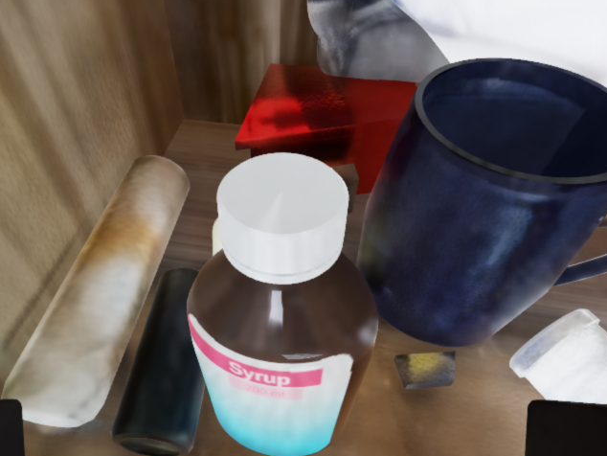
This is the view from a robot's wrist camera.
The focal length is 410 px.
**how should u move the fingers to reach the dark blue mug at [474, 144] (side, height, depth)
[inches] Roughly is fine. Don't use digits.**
right by four inches; up by three inches; forward by six inches

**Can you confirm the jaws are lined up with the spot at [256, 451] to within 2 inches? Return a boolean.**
false

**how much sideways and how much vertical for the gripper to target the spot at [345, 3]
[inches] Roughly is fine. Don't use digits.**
right by two inches; up by seven inches

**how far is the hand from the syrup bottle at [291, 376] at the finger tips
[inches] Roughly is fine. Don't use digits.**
two inches

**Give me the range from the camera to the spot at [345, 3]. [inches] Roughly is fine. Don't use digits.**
ten inches

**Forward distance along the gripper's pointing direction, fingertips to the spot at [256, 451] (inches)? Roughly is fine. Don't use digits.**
four inches

